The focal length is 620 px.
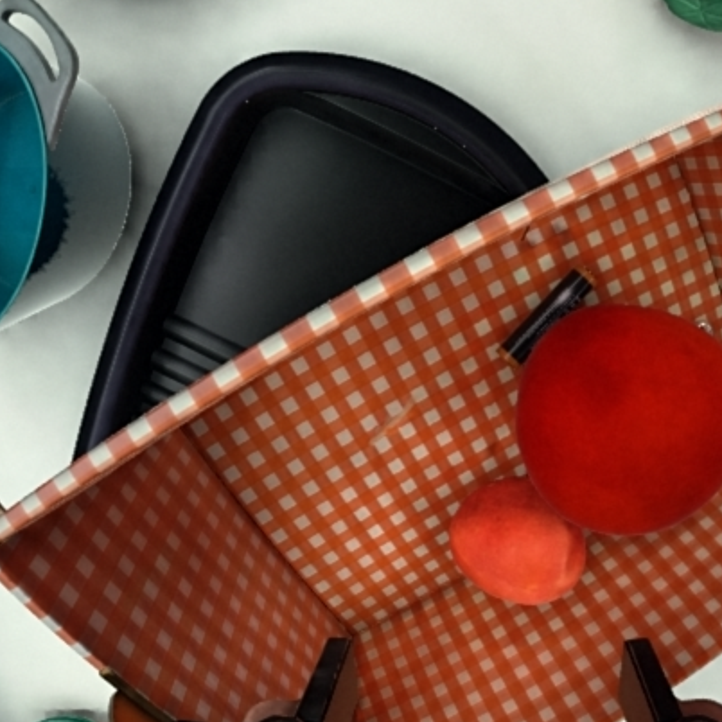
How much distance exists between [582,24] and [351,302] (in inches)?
7.64

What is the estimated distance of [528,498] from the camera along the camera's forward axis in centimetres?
21.1

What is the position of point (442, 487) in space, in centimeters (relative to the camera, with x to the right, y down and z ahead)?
(3.2, 5.0, 23.9)

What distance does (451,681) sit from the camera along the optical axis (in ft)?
0.722

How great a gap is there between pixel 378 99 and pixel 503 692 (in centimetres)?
22.5

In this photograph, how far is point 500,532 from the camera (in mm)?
206

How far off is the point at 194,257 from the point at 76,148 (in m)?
0.076

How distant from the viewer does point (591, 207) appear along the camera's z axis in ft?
0.693

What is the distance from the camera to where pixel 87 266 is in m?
0.236

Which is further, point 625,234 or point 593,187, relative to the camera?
point 625,234

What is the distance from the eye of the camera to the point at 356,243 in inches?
9.93

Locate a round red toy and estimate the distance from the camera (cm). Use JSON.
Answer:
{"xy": [532, 546], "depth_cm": 19.9}

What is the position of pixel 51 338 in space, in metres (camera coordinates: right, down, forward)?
(-0.149, -0.012, 0.274)

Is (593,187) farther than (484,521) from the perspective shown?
No

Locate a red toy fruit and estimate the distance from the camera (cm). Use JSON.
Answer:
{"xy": [642, 464], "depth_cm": 15.4}

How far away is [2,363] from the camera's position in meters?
0.279

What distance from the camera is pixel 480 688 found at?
8.34 inches

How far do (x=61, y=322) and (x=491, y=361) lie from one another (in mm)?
196
